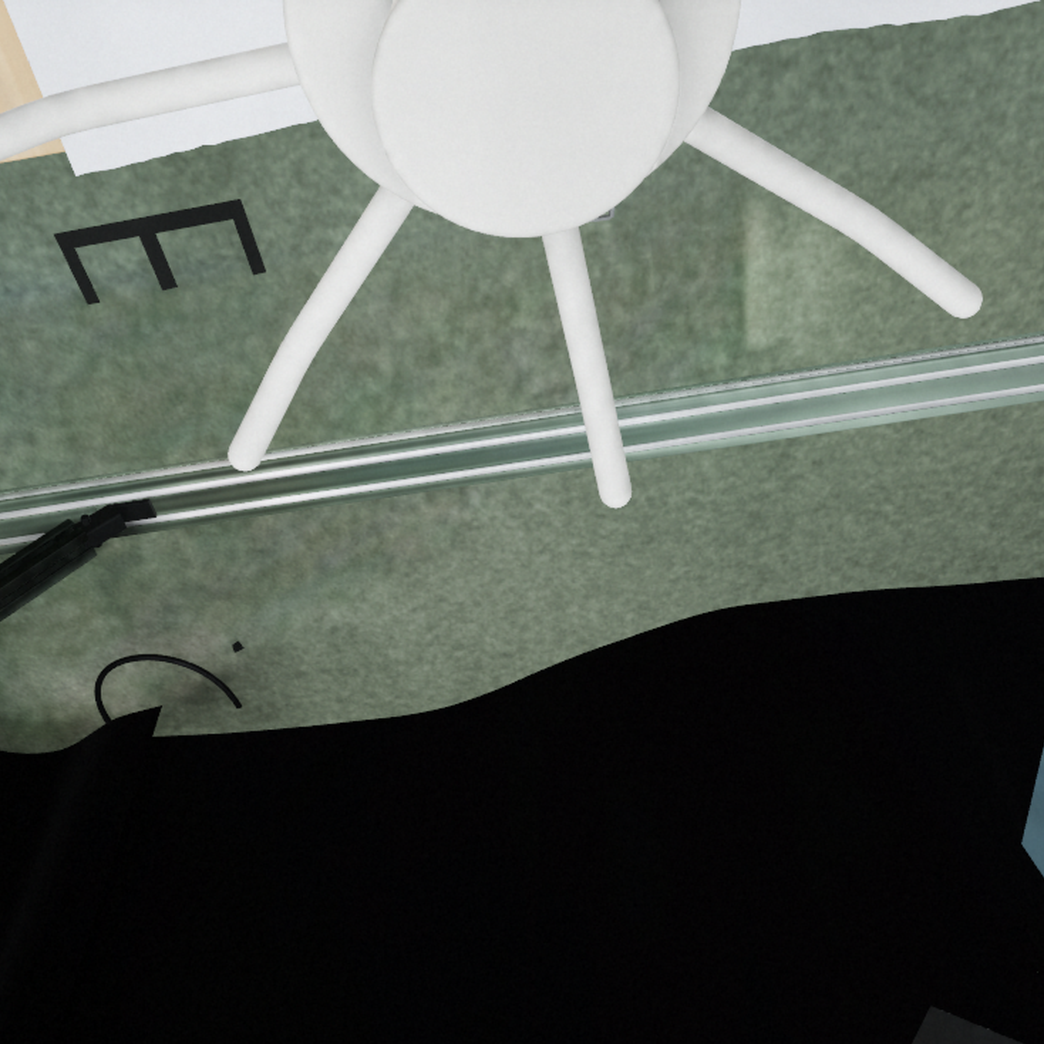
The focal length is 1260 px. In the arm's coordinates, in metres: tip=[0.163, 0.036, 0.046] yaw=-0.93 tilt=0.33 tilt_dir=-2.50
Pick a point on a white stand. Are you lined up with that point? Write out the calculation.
White stand: at (578, 127)
Where the gripper would land: (449, 203)
Offset right in the image ≈ 0.011 m
Offset up in the image ≈ 0.007 m
Image right, in the arm's axes = (cos(yaw), sin(yaw)) = (cos(-0.93), sin(-0.93)) = (0.598, -0.802)
Image up, in the arm's axes = (-sin(yaw), cos(yaw)) = (0.802, 0.598)
Move = offset right * image right + offset up * image up = 0.011 * (0.598, -0.802) + 0.007 * (0.802, 0.598) = (0.012, -0.005) m
New position = tip + move = (0.163, 0.036) + (0.012, -0.005) = (0.175, 0.031) m
Distance to move = sqrt(0.012^2 + (-0.005)^2) = 0.013 m
Lined up (within 0.02 m)? 0.013 < 0.02, so yes
